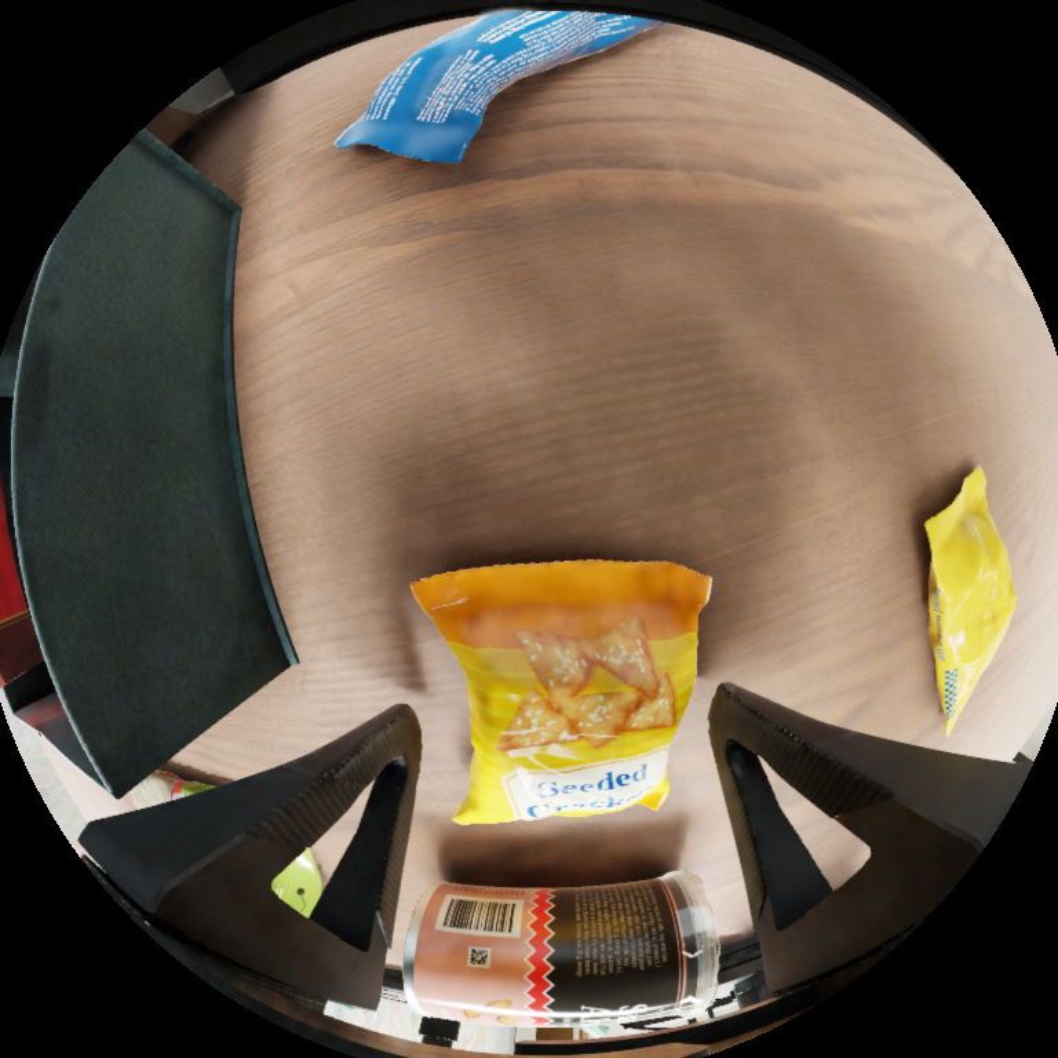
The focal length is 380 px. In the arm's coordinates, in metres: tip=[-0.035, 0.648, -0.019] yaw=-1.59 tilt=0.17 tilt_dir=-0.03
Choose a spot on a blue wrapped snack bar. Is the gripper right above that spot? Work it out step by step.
Blue wrapped snack bar: pixel (456, 101)
Where the gripper would land: (563, 696)
Offset right in the image ≈ -0.017 m
Offset up in the image ≈ 0.171 m
Image right, in the arm's axes = (cos(yaw), sin(yaw)) = (cos(-1.59), sin(-1.59)) = (-0.019, -1.000)
Image up, in the arm's axes = (-sin(yaw), cos(yaw)) = (1.000, -0.019)
Move = offset right × image right + offset up × image up = -0.017 × (-0.019, -1.000) + 0.171 × (1.000, -0.019) = (0.171, 0.014) m
Target = tip + move = (-0.035, 0.648) + (0.171, 0.014) = (0.136, 0.662) m
Distance to move = √(0.171² + 0.014²) = 0.172 m
Lined up (within 0.02 m)? 0.172 ≥ 0.02, so no
